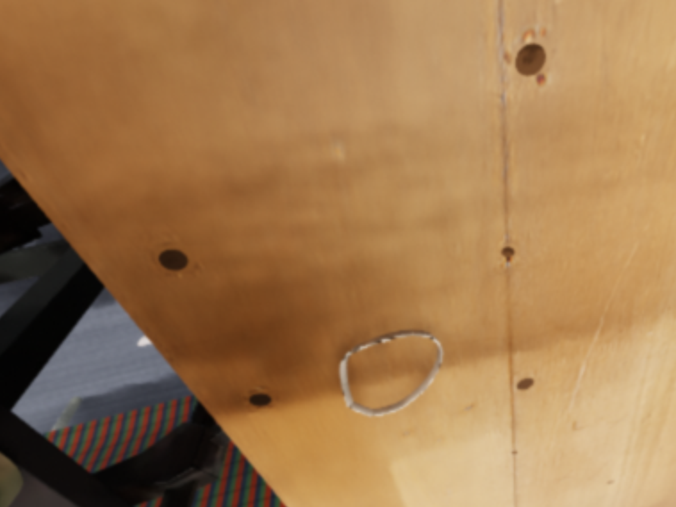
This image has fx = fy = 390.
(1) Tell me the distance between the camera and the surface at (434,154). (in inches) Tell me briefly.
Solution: Its depth is about 4.8 inches.
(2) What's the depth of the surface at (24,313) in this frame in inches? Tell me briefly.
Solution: Roughly 32.4 inches.
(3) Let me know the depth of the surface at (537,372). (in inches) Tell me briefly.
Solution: The surface at (537,372) sits about 7.3 inches away.
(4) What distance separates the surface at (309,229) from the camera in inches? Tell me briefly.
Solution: I'd estimate 5.4 inches.
